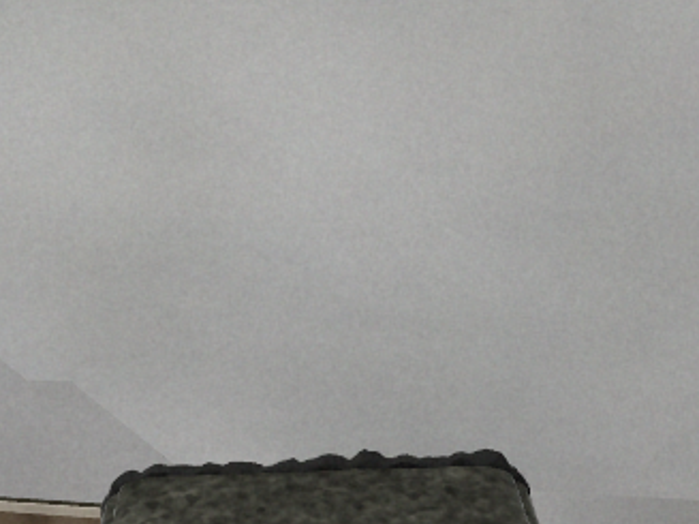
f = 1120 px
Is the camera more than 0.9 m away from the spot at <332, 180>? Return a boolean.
False
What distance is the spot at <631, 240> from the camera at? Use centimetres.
42.1 cm
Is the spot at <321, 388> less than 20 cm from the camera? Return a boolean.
False
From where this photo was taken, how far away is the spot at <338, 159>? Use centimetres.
44.1 cm
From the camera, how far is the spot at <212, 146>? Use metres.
0.454 m
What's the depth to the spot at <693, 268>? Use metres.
0.419 m
